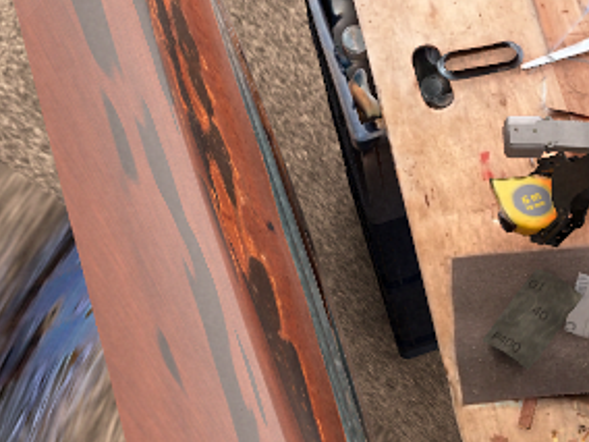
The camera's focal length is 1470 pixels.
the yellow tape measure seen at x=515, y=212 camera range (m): 1.7
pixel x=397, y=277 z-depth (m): 2.4
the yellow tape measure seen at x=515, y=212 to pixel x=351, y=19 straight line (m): 0.4
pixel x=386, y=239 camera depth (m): 2.3
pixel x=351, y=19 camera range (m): 2.0
